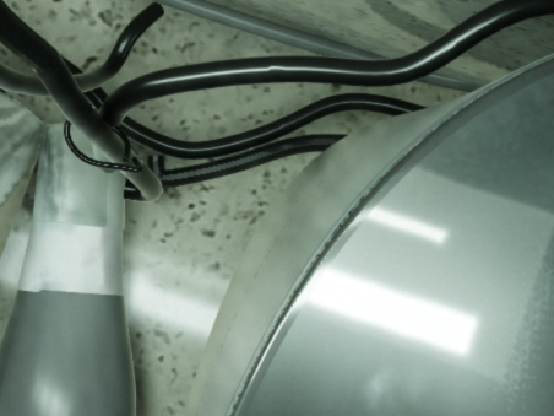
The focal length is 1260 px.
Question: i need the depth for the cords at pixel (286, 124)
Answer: approx. 0.474 meters

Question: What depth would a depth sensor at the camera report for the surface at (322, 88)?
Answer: approx. 0.483 meters

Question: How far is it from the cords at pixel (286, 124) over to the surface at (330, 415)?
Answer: approx. 0.304 meters

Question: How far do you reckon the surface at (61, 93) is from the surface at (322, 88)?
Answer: approx. 0.183 meters

